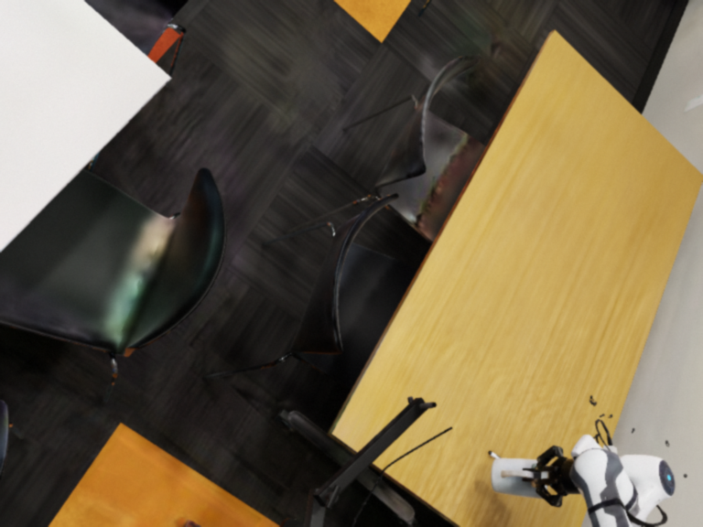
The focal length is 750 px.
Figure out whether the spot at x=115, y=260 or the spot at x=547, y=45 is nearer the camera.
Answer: The spot at x=115, y=260
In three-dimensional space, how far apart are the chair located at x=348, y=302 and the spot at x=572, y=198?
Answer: 0.76 meters
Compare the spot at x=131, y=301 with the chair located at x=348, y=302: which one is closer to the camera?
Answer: The spot at x=131, y=301
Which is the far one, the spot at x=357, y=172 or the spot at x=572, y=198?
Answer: The spot at x=357, y=172
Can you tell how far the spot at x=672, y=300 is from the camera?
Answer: 2.55 meters
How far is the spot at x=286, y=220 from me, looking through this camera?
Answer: 2.71 meters
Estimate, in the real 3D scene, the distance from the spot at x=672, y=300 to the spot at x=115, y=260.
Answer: 1.81 meters
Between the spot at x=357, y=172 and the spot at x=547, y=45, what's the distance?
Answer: 0.86 meters
